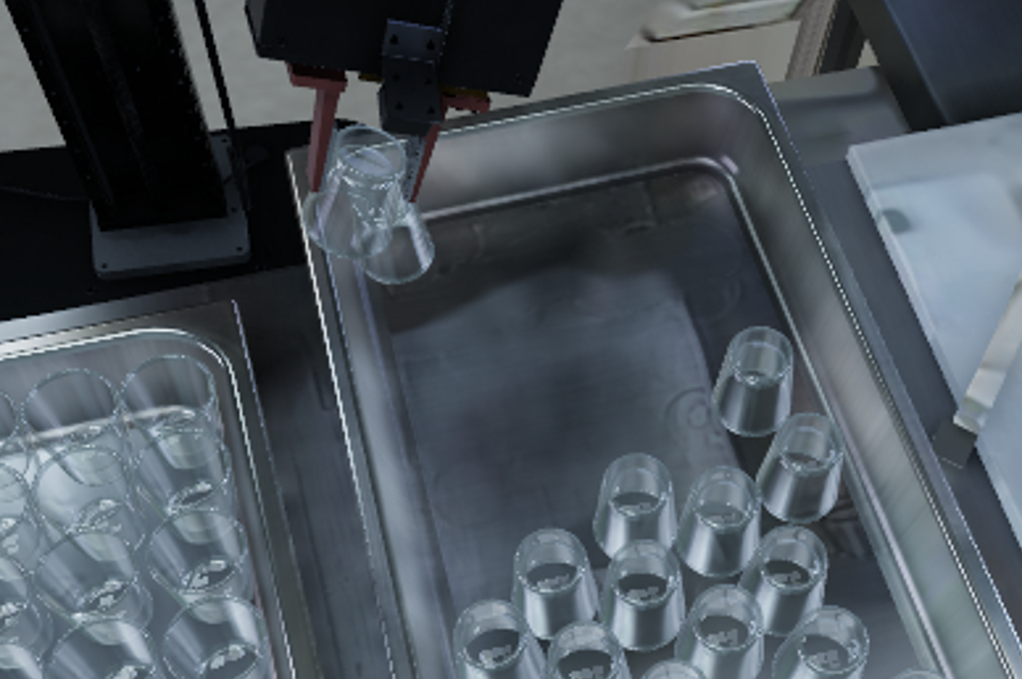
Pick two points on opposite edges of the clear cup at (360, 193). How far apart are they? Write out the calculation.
True size ≈ 4.3 cm
Edge pixels: (327, 177), (397, 211)
Apparent size = √((397 − 327)² + (211 − 177)²) = 78 px
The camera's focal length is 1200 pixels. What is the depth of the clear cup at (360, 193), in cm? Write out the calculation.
Depth = focal length × true size ÷ apparent size = 1200 × 4.3 ÷ 78 = 66.2 cm
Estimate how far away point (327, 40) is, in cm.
57.3
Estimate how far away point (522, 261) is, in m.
0.834
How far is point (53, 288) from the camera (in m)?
1.369
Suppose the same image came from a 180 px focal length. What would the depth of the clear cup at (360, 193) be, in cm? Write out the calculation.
Depth = focal length × true size ÷ apparent size = 180 × 4.3 ÷ 78 = 9.9 cm
